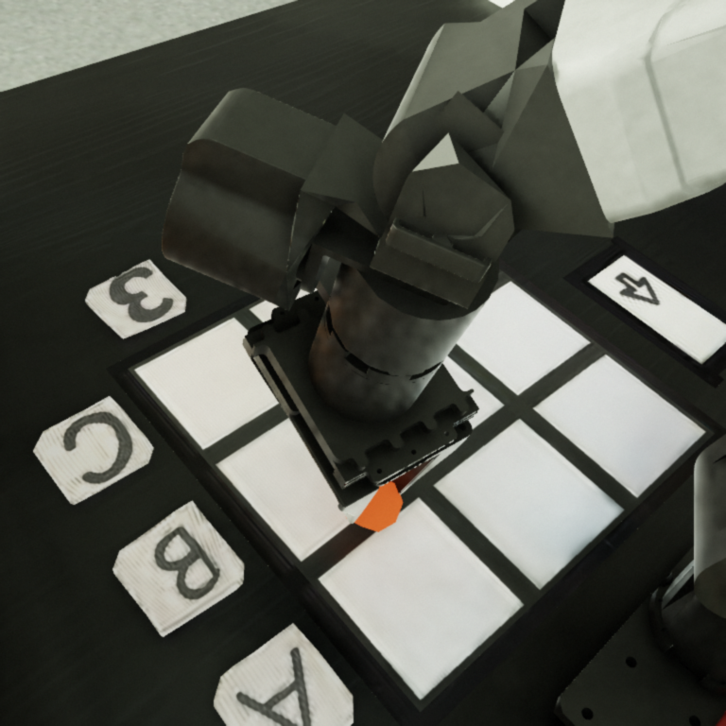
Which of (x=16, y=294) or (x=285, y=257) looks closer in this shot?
(x=285, y=257)

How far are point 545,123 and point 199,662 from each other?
33.7cm

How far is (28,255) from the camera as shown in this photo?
1.981 ft

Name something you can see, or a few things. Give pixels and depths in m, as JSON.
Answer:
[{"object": "label", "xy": [130, 302], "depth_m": 0.581}]

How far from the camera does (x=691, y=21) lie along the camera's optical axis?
0.624 feet

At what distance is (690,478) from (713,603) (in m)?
0.187

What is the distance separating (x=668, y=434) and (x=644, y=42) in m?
0.410

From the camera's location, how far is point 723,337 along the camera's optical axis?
623mm

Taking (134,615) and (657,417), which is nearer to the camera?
(134,615)

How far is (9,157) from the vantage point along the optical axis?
67.8 centimetres

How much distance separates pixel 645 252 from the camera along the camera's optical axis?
68.1cm

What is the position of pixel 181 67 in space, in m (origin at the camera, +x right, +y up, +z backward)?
(-0.184, 0.299, -0.797)

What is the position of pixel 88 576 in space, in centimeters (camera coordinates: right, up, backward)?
(-15.6, -12.1, -44.6)

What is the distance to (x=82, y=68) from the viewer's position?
2.551 ft

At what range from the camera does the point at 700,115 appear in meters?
0.204

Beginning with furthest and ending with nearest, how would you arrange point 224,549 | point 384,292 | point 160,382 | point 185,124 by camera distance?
point 185,124 > point 160,382 > point 224,549 > point 384,292

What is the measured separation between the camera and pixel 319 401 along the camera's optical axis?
370 mm

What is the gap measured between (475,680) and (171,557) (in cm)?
18.5
